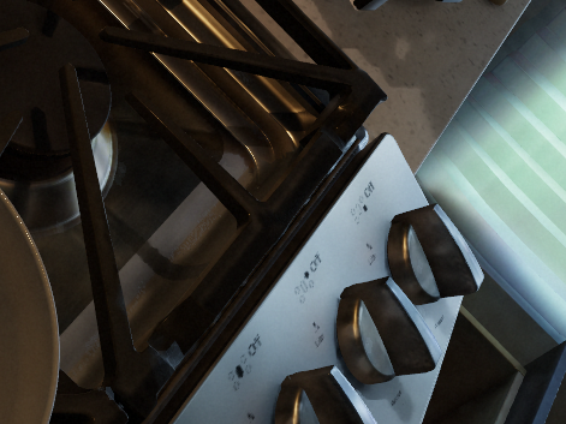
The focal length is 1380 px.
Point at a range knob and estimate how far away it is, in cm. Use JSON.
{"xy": [446, 266], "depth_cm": 75.0}
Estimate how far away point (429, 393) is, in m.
0.749
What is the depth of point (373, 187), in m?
0.756
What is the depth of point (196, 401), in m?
0.595
